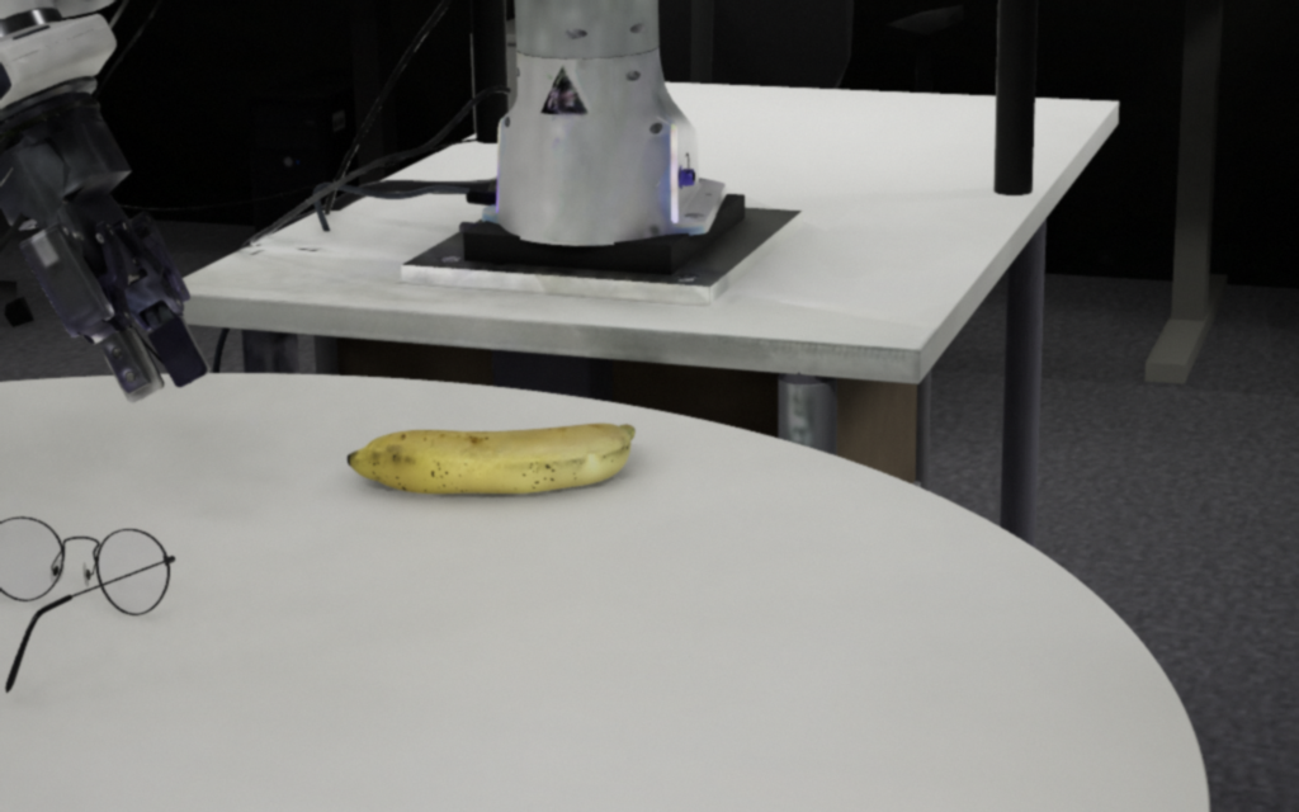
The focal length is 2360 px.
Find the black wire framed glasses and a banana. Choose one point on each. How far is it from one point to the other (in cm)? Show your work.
Black wire framed glasses: pixel (123, 558), depth ~ 127.1 cm
Banana: pixel (514, 473), depth ~ 143.6 cm
Gap across the image ~ 20.5 cm
Depth gap = 143.6 - 127.1 = 16.5 cm
Distance = sqrt(gap across the image**2 + depth gap**2) = sqrt(20.5**2 + 16.5**2) = 26.3 cm
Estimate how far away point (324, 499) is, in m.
1.447
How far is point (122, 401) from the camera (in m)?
1.656
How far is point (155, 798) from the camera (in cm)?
105.8
